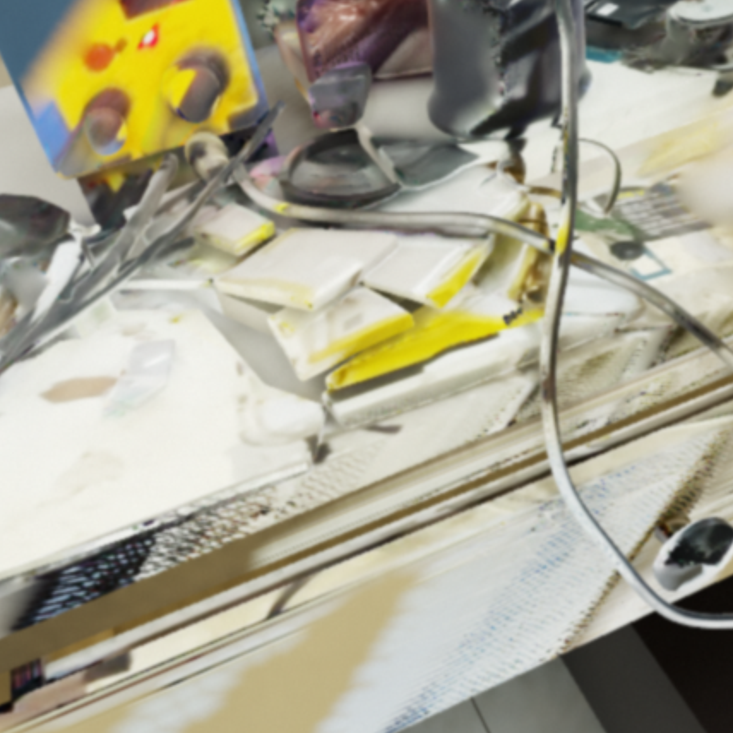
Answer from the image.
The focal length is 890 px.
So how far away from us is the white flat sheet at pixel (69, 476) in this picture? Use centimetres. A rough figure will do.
33 centimetres

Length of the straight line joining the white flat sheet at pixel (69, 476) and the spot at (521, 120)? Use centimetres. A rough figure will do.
23 centimetres

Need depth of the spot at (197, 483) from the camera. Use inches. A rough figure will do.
12 inches

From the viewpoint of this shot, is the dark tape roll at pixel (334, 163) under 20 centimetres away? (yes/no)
no

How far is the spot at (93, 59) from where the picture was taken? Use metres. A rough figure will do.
0.42 metres

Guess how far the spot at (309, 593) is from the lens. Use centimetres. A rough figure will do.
33 centimetres

